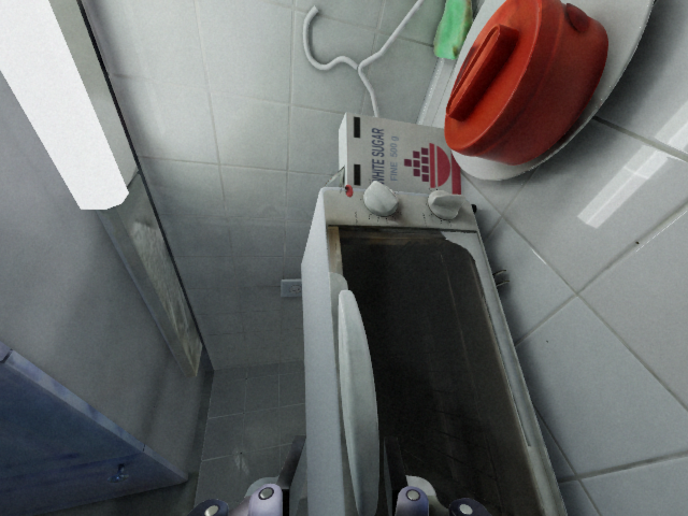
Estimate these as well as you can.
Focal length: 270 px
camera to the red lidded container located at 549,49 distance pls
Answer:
17.1 centimetres.
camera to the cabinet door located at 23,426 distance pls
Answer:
34.5 centimetres.
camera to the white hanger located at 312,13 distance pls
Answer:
34.4 centimetres.
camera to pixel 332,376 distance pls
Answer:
21.0 centimetres.
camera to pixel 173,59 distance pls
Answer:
36.4 centimetres.
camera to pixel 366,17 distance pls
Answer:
35.9 centimetres.
